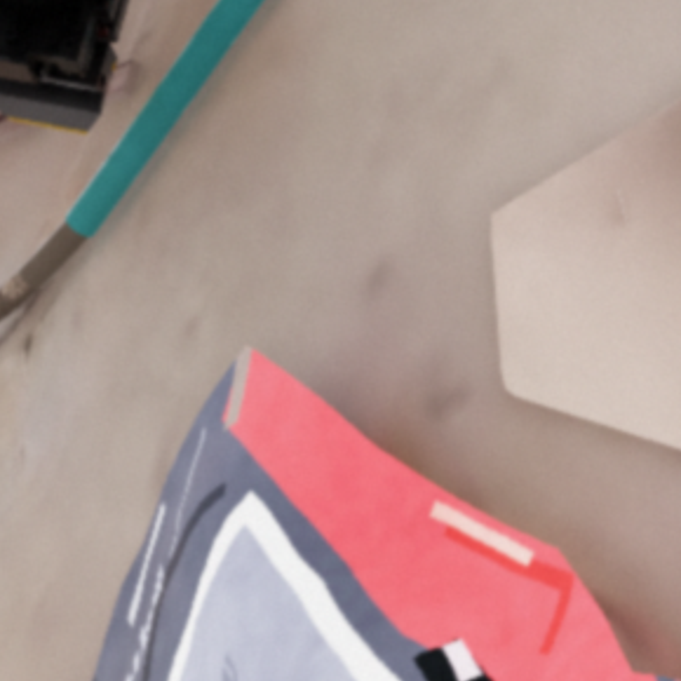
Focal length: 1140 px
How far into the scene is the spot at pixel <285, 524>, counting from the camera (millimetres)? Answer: 293 millimeters
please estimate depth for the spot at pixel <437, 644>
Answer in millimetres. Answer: 254 millimeters
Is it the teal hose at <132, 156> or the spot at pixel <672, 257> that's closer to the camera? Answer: The spot at pixel <672, 257>
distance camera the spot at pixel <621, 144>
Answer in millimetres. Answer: 288 millimeters
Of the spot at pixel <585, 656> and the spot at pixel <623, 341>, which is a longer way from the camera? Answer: The spot at pixel <623, 341>
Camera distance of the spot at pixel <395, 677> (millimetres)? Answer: 253 millimeters
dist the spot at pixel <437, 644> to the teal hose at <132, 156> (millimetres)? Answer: 297 millimeters
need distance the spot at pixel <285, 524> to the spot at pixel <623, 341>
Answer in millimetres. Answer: 94 millimeters
